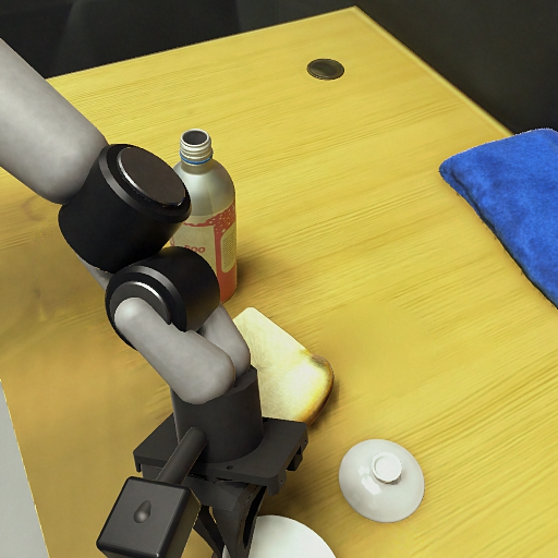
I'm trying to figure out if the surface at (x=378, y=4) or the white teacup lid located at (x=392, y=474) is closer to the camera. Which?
The white teacup lid located at (x=392, y=474)
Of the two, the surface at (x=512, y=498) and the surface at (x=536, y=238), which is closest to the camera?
The surface at (x=512, y=498)
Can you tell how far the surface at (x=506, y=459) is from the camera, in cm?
55.8 centimetres
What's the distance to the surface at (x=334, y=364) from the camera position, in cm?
61.6 centimetres
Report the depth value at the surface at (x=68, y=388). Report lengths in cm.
58.8 centimetres
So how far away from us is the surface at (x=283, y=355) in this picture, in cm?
57.8 centimetres
